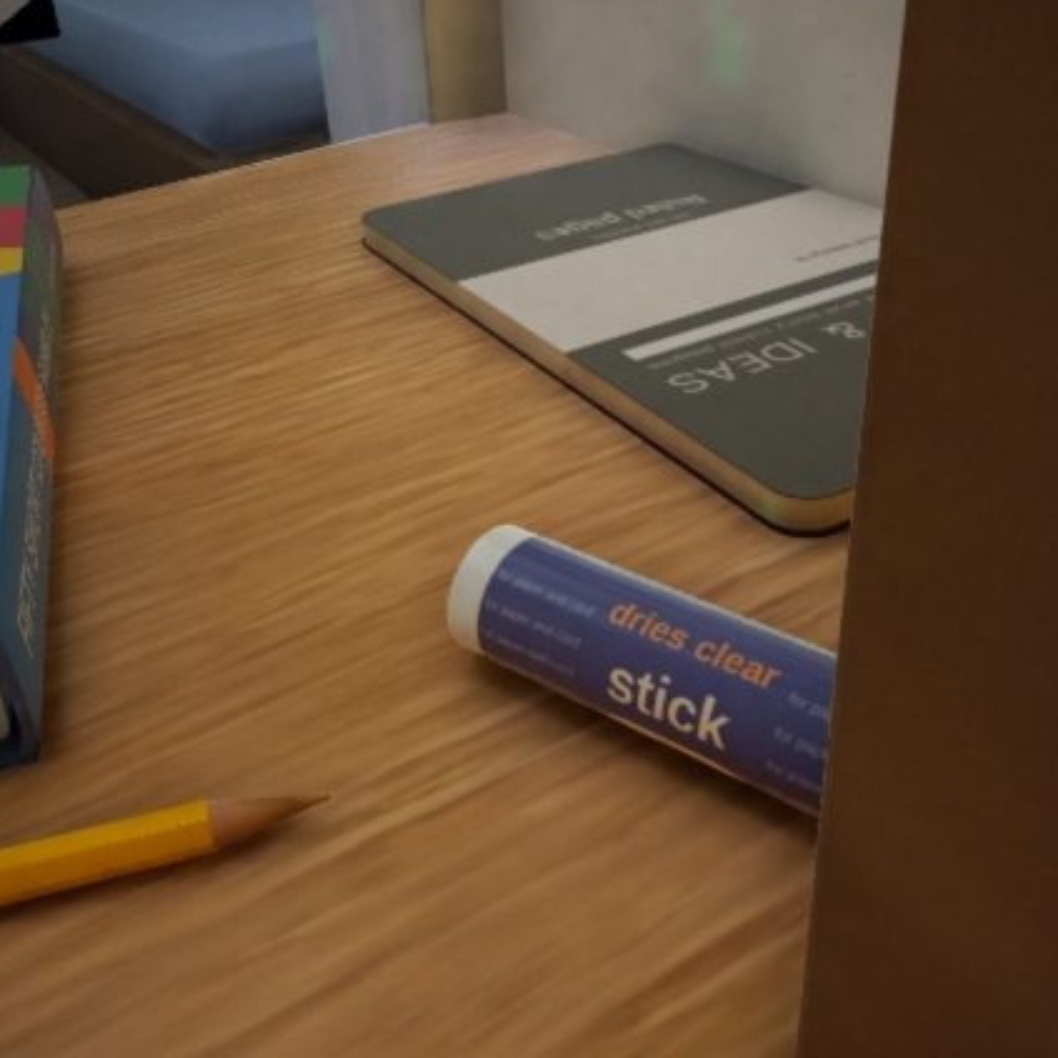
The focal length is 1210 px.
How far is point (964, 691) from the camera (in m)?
0.086
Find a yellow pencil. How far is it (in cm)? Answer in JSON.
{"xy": [1, 884], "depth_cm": 16.3}
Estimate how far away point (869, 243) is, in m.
0.335
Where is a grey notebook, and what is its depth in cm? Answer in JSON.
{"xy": [716, 261], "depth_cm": 32.9}
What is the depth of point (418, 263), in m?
0.345
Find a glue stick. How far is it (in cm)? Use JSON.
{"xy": [704, 661], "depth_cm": 17.2}
